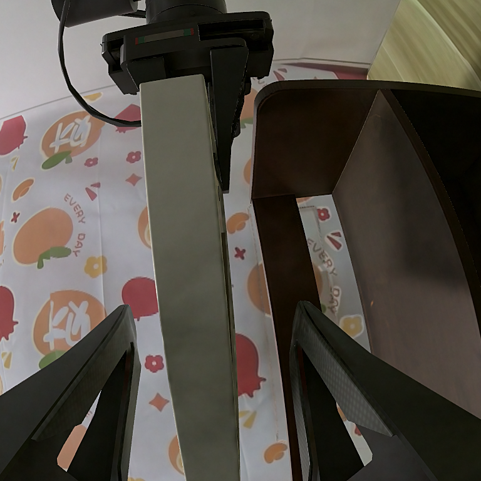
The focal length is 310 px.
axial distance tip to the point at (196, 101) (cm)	2.3
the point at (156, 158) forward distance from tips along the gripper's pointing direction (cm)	1.6
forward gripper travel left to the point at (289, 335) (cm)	16.4
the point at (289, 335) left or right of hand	right
